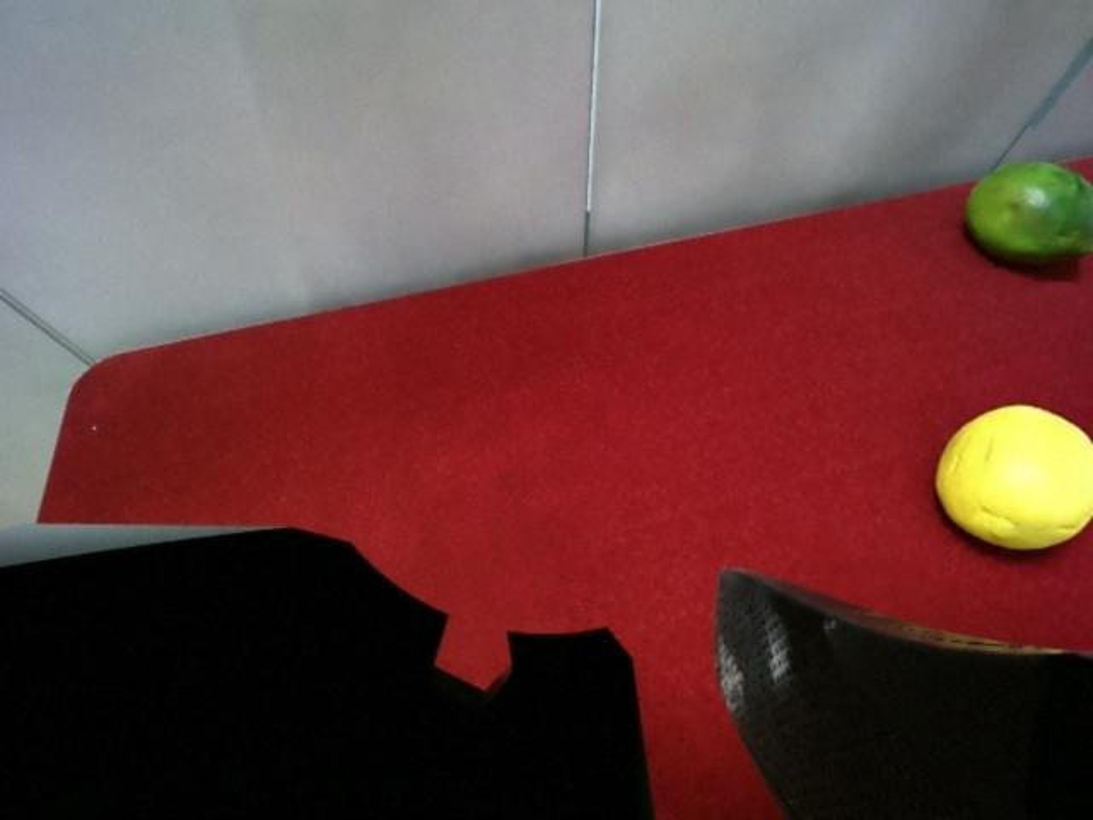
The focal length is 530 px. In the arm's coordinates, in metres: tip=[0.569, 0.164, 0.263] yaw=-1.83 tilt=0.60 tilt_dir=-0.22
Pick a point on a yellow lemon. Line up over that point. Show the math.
Yellow lemon: pixel (1032, 496)
Where the gripper would land: (542, 680)
Error right in the picture ≈ 0.233 m
Error up in the picture ≈ 0.073 m
Picture right, in the arm's axes = (cos(yaw), sin(yaw)) = (cos(-1.83), sin(-1.83)) = (-0.256, -0.967)
Picture up, in the arm's axes = (-sin(yaw), cos(yaw)) = (0.967, -0.256)
Move = error right × picture right + error up × picture up = 0.233 × (-0.256, -0.967) + 0.073 × (0.967, -0.256) = (0.011, -0.244) m
Target = tip + move = (0.569, 0.164) + (0.011, -0.244) = (0.580, -0.080) m
Length of the move = √(0.011² + (-0.244)²) = 0.244 m
Lined up to begin with (within 0.02 m)? 0.244 ≥ 0.02, so no
